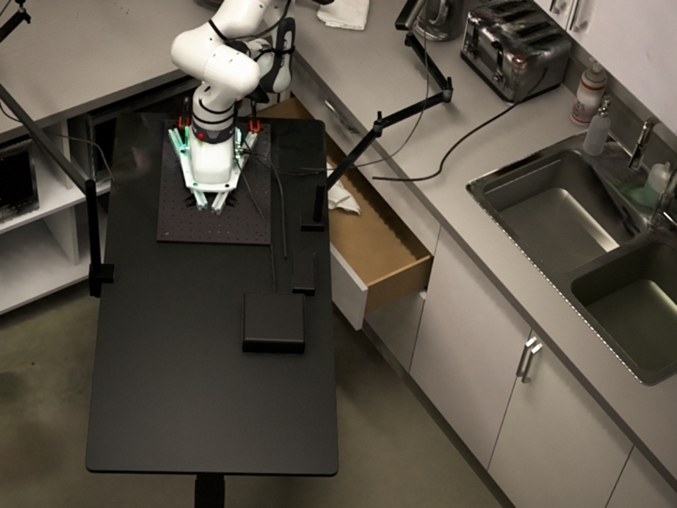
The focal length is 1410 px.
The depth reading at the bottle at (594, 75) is 4.03 metres.
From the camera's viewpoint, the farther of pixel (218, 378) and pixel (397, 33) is pixel (397, 33).
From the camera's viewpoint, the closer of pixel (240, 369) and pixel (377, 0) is pixel (240, 369).
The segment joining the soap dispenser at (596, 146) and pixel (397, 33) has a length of 0.74 metres.
